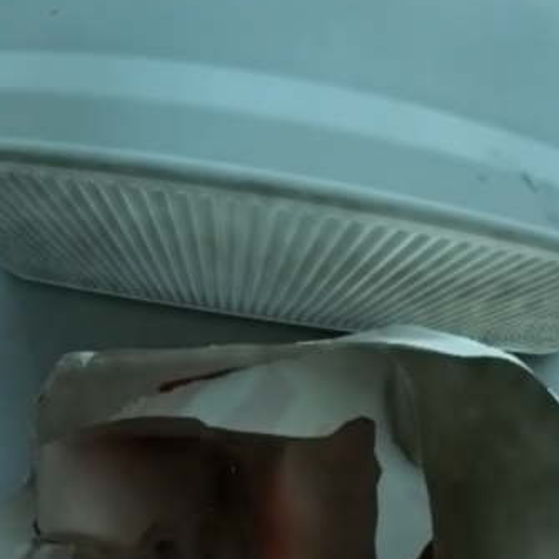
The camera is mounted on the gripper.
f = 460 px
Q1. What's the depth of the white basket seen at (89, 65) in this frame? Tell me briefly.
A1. The distance from the camera to the white basket seen at (89, 65) is 0.108 meters.

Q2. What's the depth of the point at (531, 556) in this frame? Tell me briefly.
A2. The distance from the camera to the point at (531, 556) is 0.099 meters.

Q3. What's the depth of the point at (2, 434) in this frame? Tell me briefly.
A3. The distance from the camera to the point at (2, 434) is 0.227 meters.

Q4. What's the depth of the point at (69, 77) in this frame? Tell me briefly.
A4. The distance from the camera to the point at (69, 77) is 0.105 meters.

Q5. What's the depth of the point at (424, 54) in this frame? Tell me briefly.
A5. The distance from the camera to the point at (424, 54) is 0.122 meters.

